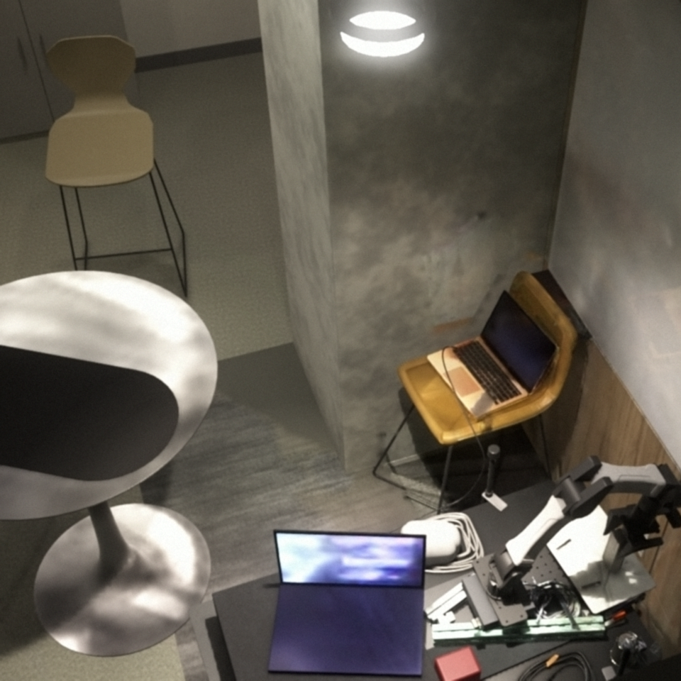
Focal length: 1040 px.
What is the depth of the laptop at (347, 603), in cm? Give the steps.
Physical size ≈ 35.5 cm
Opposite edges: (277, 601), (423, 606)
Apparent size = √((423 - 277)² + (606 - 601)²) = 146 px
Distance = focal length · physical size / apparent size = 1040 · 35.5 / 146 = 252.9 cm
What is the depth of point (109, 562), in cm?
354.0
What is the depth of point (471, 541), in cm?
282.3
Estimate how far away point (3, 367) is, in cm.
294.7
